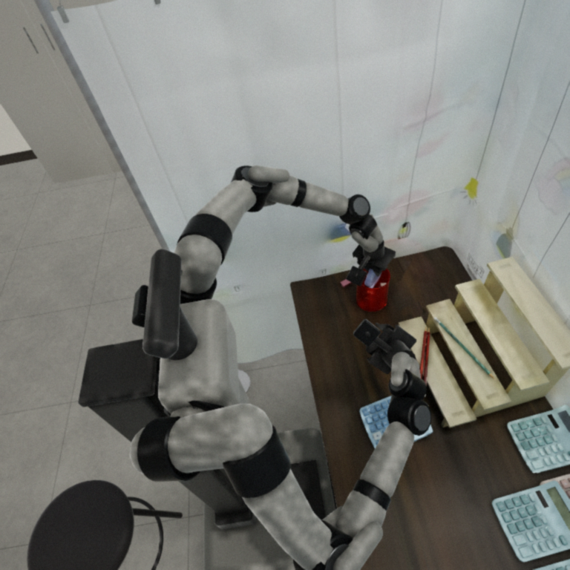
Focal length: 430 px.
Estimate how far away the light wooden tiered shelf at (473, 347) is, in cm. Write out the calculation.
True size ≈ 32.4 cm
Edges: (427, 367), (555, 312)
Size in the image = √((555 − 427)² + (367 − 312)²) = 139 px
Distance from the camera = focal length × true size ÷ size in the image = 430 × 32.4 ÷ 139 = 100.2 cm
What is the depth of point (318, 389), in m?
1.201
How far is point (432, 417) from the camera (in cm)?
111.2
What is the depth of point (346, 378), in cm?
120.9
